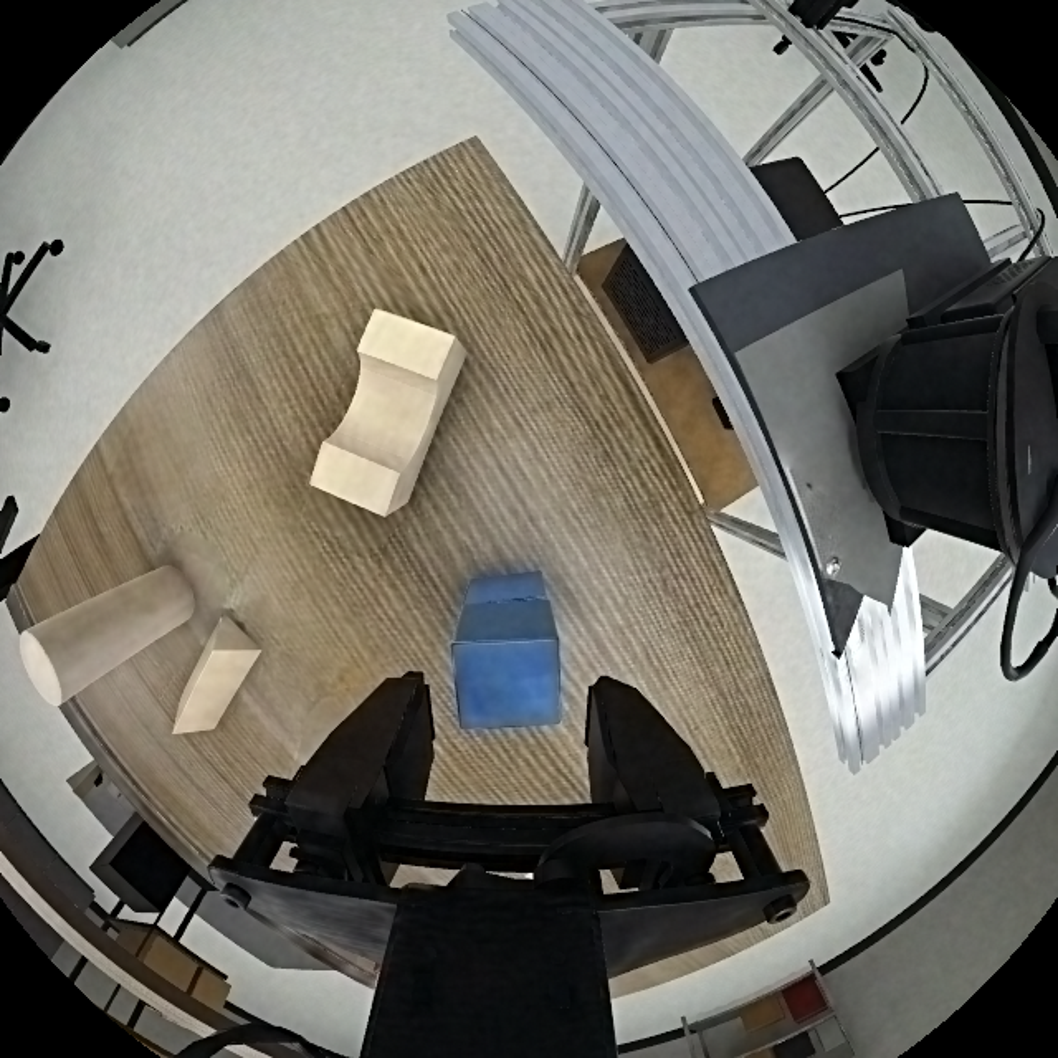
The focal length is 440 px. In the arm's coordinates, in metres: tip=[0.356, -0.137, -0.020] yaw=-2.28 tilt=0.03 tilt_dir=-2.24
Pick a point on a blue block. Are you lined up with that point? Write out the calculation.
Blue block: pixel (516, 633)
Spot straight below the gripper: (510, 696)
Error right in the image: about 0.002 m
Error up in the image: about 0.018 m
Image right, in the arm's axes = (cos(yaw), sin(yaw)) = (cos(-2.28), sin(-2.28)) = (-0.651, -0.759)
Image up, in the arm's axes = (-sin(yaw), cos(yaw)) = (0.759, -0.651)
Move = error right * image right + error up * image up = 0.002 * (-0.651, -0.759) + 0.018 * (0.759, -0.651) = (0.012, -0.013) m
Goal = tip + move = (0.356, -0.137) + (0.012, -0.013) = (0.368, -0.150) m
Distance to move = sqrt(0.012^2 + (-0.013)^2) = 0.018 m
Lined up (within 0.02 m)? 0.018 < 0.02, so yes
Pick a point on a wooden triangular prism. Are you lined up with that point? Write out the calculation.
Wooden triangular prism: pixel (233, 647)
Spot straight below the gripper: (510, 696)
Error right in the image: about -0.123 m
Error up in the image: about -0.013 m, after correcting for the viewing angle (in raw pixels, the point is above the landing spot)
Image right, in the arm's axes = (cos(yaw), sin(yaw)) = (cos(-2.28), sin(-2.28)) = (-0.651, -0.759)
Image up, in the arm's axes = (-sin(yaw), cos(yaw)) = (0.759, -0.651)
Move = error right * image right + error up * image up = -0.123 * (-0.651, -0.759) + (-0.013) * (0.759, -0.651) = (0.070, 0.102) m
Goal = tip + move = (0.356, -0.137) + (0.070, 0.102) = (0.426, -0.035) m
Distance to move = sqrt(0.070^2 + 0.102^2) = 0.124 m
Lined up (within 0.02 m)? 0.124 >= 0.02, so no
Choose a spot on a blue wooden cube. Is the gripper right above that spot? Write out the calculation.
Blue wooden cube: pixel (518, 592)
Spot straight below the gripper: (510, 696)
Error right in the image: about 0.003 m
Error up in the image: about 0.018 m
Image right, in the arm's axes = (cos(yaw), sin(yaw)) = (cos(-2.28), sin(-2.28)) = (-0.651, -0.759)
Image up, in the arm's axes = (-sin(yaw), cos(yaw)) = (0.759, -0.651)
Move = error right * image right + error up * image up = 0.003 * (-0.651, -0.759) + 0.018 * (0.759, -0.651) = (0.012, -0.014) m
Goal = tip + move = (0.356, -0.137) + (0.012, -0.014) = (0.368, -0.151) m
Distance to move = sqrt(0.012^2 + (-0.014)^2) = 0.018 m
Lined up (within 0.02 m)? 0.018 < 0.02, so yes
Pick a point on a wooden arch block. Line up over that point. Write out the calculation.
Wooden arch block: pixel (424, 376)
Spot straight below the gripper: (510, 696)
Error right in the image: about -0.025 m
Error up in the image: about 0.089 m
Image right, in the arm's axes = (cos(yaw), sin(yaw)) = (cos(-2.28), sin(-2.28)) = (-0.651, -0.759)
Image up, in the arm's axes = (-sin(yaw), cos(yaw)) = (0.759, -0.651)
Move = error right * image right + error up * image up = -0.025 * (-0.651, -0.759) + 0.089 * (0.759, -0.651) = (0.084, -0.039) m
Goal = tip + move = (0.356, -0.137) + (0.084, -0.039) = (0.440, -0.176) m
Distance to move = sqrt(0.084^2 + (-0.039)^2) = 0.093 m
Lined up already (within 0.02 m)? 0.093 >= 0.02, so no
